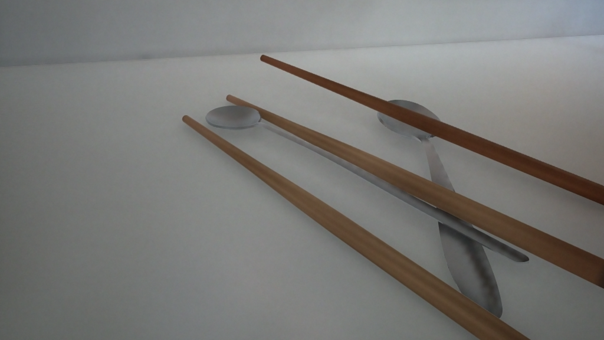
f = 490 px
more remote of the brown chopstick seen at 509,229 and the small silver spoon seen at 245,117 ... the small silver spoon
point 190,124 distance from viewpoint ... 27.7 centimetres
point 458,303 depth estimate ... 16.1 centimetres
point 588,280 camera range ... 16.7 centimetres
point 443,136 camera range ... 26.7 centimetres
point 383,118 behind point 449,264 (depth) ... 10.8 centimetres
